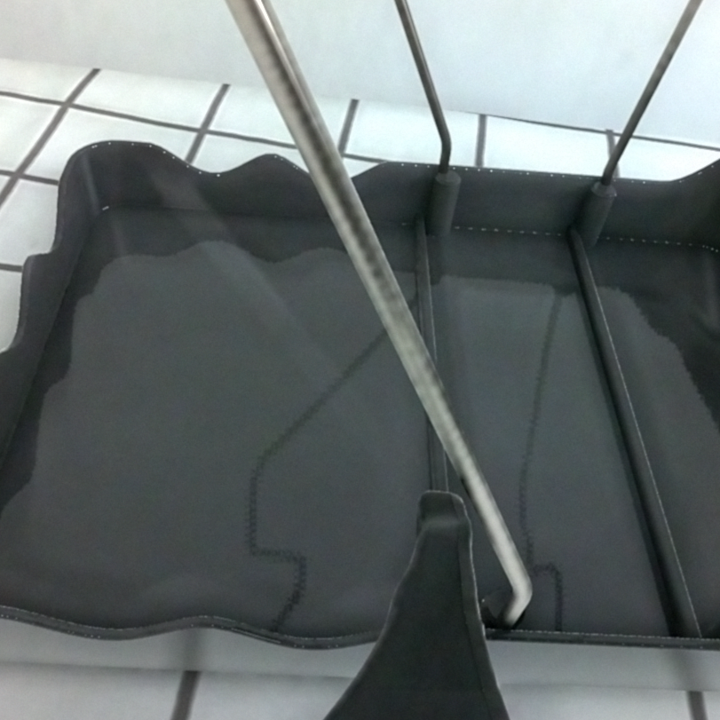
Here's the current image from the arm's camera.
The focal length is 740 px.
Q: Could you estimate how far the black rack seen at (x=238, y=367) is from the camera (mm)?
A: 182 millimetres.
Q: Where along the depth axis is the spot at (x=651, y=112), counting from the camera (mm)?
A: 275 millimetres.
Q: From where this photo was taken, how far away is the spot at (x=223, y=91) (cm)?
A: 27.2 centimetres.
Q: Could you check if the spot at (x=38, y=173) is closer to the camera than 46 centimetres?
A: Yes.
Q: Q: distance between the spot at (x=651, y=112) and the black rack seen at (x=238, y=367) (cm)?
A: 18.8 centimetres.
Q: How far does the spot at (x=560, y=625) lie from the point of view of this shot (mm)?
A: 145 millimetres.
